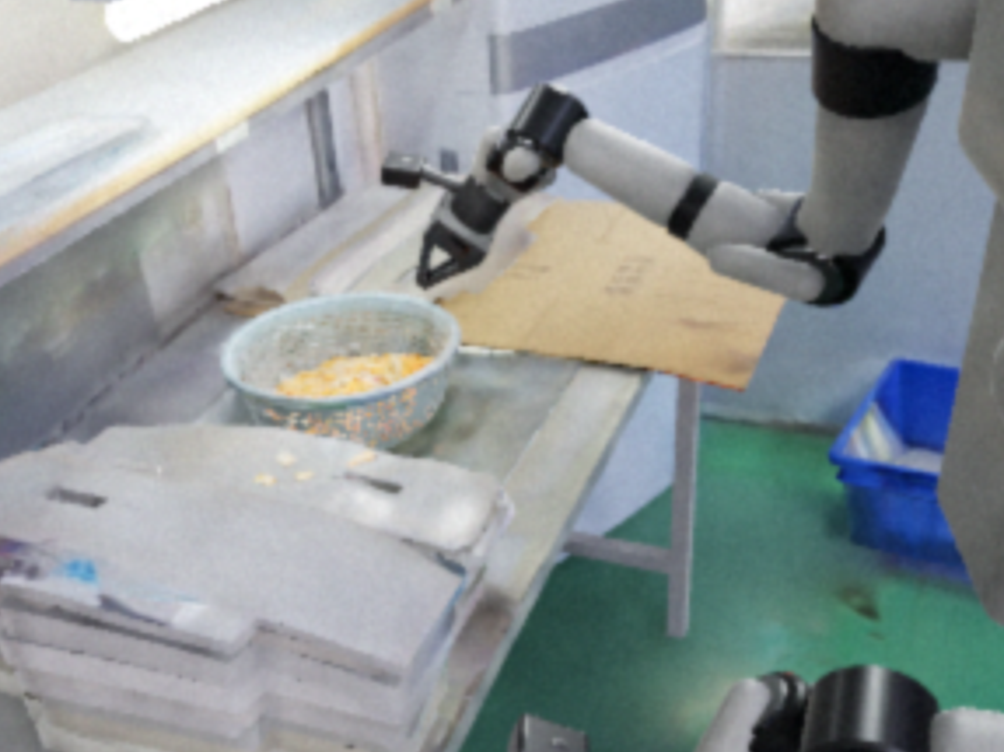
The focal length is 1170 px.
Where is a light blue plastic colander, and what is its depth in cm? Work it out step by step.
Pixel: (435, 327)
Opposite edges: (230, 338), (447, 384)
Span in pixels = √((447 − 230)² + (384 − 338)²) = 222 px
Physical span ≈ 25.9 cm
Depth = focal length × physical span / span in pixels = 1170 × 25.9 / 222 = 136.5 cm
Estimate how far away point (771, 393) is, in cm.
262.9
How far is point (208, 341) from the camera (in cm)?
156.9
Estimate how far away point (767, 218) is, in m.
1.061
